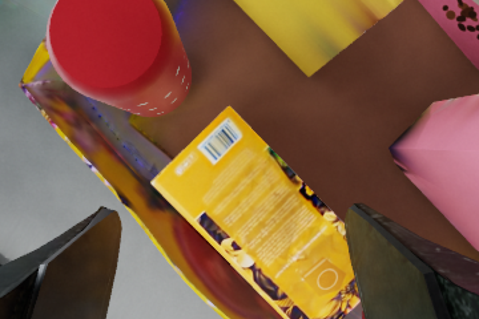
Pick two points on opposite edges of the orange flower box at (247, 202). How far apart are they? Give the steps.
Real size ≈ 13.0 cm
Opposite edges: (189, 143), (352, 309)
Size in pixels = √((352 − 189)² + (309 − 143)²) = 233 px
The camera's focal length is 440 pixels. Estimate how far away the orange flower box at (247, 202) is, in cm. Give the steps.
Distance from the camera = focal length × real size ÷ size in pixels = 440 × 13.0 ÷ 233 = 24.5 cm
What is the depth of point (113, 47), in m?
0.189
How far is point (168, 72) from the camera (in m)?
0.206
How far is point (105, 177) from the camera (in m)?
0.286
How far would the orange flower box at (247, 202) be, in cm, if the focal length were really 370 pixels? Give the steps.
Distance from the camera = focal length × real size ÷ size in pixels = 370 × 13.0 ÷ 233 = 20.6 cm
